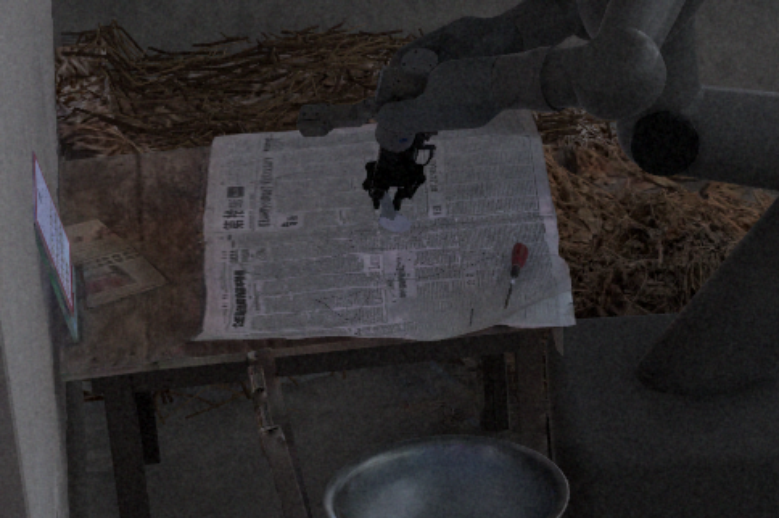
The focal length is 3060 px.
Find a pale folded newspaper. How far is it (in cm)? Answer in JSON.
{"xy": [115, 256], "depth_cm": 472.3}
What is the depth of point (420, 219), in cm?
478.6
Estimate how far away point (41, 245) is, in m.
4.403
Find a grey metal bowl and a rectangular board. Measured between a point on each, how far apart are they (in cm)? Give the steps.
Grey metal bowl: at (517, 496), depth ≈ 453.5 cm
Rectangular board: at (45, 234), depth ≈ 444.1 cm
Offset in the image plane ≈ 78.5 cm
Depth offset = 453.5 - 444.1 = 9.4 cm
Straight-line distance = sqrt(offset in the image plane^2 + depth offset^2) = sqrt(78.5^2 + 9.4^2) = 79.1 cm
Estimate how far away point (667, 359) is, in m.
4.833
